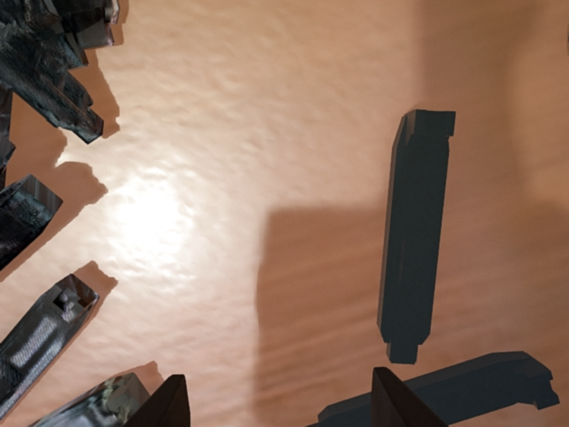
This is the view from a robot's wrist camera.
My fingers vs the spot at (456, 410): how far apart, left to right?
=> Right by 6 centimeters
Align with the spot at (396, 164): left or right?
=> Right
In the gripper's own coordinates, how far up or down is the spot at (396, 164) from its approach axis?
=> Up by 3 centimeters
